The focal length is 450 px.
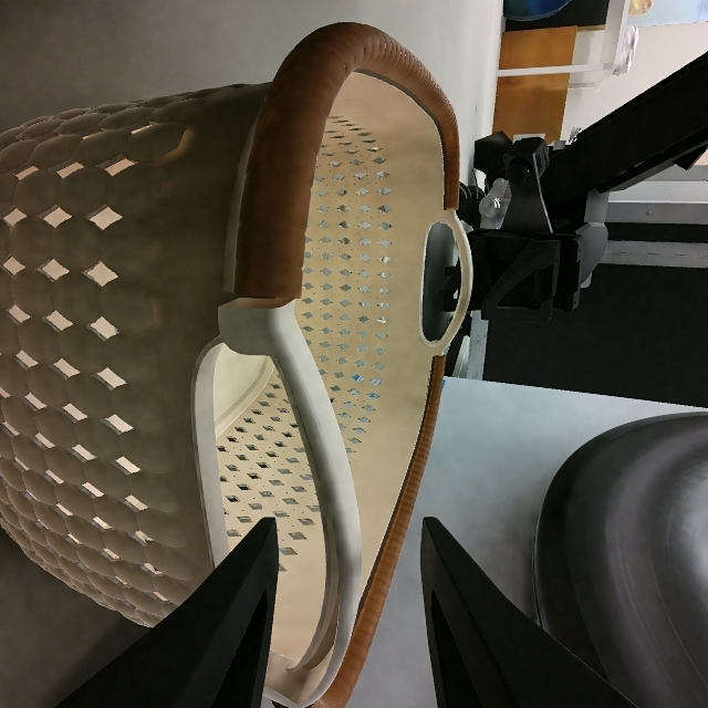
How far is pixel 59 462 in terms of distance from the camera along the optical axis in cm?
13.1

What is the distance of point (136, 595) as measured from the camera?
0.145 meters

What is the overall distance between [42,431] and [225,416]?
212 mm

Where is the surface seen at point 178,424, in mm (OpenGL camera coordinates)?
(-42, -17, -109)

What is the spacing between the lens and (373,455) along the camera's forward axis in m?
0.323

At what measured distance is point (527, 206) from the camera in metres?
0.387

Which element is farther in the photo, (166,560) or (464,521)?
(464,521)

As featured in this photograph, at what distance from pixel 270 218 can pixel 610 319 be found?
108.4cm

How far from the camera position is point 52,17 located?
0.190 m

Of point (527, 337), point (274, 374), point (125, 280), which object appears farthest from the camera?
point (527, 337)

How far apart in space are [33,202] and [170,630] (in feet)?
0.349

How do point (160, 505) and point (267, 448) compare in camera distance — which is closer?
point (160, 505)

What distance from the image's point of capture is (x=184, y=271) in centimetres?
9.8

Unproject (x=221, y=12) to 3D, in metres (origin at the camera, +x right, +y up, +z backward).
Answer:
(-0.085, 0.220, -0.293)

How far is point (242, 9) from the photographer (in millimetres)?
314

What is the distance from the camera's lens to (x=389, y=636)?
0.790ft

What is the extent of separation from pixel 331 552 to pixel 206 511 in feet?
0.103

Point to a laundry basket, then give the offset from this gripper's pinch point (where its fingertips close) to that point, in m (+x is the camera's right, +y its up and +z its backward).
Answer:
[199,263], offset (-0.032, 0.062, 0.008)
